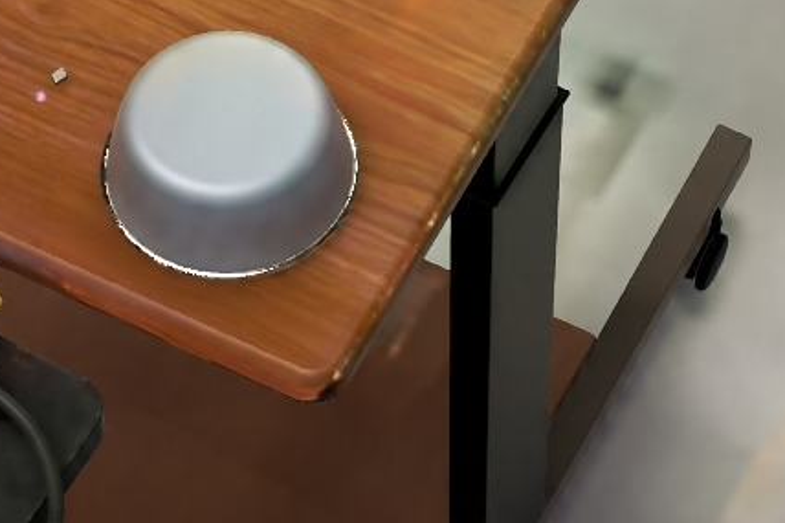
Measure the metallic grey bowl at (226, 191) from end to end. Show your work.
Actual span ≈ 11.5 cm
Opposite edges: (115, 226), (329, 95)
Apparent span = √((329 - 115)² + (226 - 95)²) = 251 px
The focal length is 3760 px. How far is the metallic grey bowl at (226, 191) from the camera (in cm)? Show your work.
Depth = focal length · actual span / apparent span = 3760 · 11.5 / 251 = 172.3 cm
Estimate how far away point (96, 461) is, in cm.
241.9
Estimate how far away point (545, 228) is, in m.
2.085
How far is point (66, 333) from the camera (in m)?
2.475
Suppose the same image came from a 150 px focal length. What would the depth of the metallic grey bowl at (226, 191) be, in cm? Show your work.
Depth = focal length · actual span / apparent span = 150 · 11.5 / 251 = 6.9 cm
